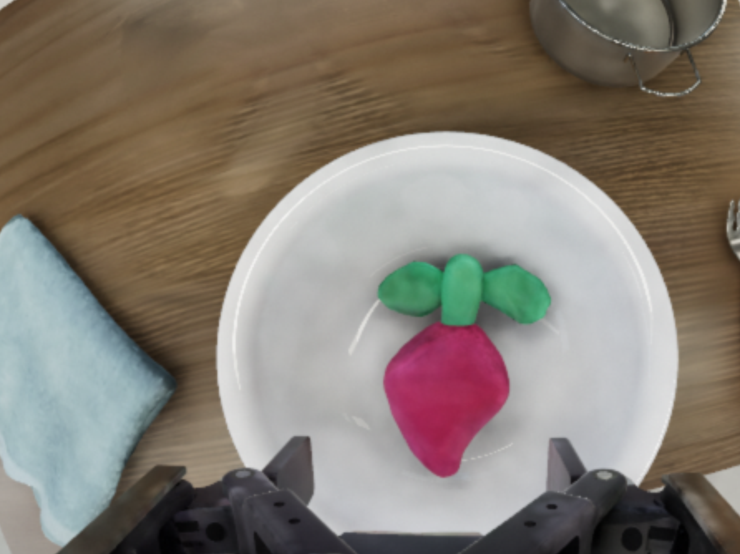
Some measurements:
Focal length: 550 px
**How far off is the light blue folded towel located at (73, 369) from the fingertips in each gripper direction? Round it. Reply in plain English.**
22 centimetres left, 1 centimetre up and 9 centimetres forward in the hand's frame.

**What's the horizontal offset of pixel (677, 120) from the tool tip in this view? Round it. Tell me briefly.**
14 centimetres right or so.

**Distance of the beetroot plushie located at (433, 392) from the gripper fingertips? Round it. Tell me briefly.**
I'd put it at 7 centimetres.

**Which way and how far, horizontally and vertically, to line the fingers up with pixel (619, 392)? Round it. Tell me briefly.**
Shift 9 centimetres right and 1 centimetre up.

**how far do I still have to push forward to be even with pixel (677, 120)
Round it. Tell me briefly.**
Pixel (677, 120) is 12 centimetres ahead.

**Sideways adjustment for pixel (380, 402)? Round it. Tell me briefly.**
My estimate is 3 centimetres left.

